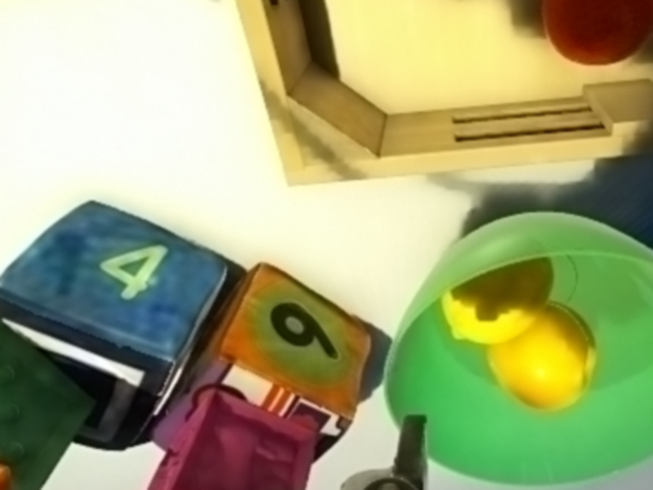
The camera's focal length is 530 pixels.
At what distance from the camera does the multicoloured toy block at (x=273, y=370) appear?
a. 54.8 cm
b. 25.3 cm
b
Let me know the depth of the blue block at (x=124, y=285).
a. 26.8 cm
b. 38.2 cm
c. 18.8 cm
a
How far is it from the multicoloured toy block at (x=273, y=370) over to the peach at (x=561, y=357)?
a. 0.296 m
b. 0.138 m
b
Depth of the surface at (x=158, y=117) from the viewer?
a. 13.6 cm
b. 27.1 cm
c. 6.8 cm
b
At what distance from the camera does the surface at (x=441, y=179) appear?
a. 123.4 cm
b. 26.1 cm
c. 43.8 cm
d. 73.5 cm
b
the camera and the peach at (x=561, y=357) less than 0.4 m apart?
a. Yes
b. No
a
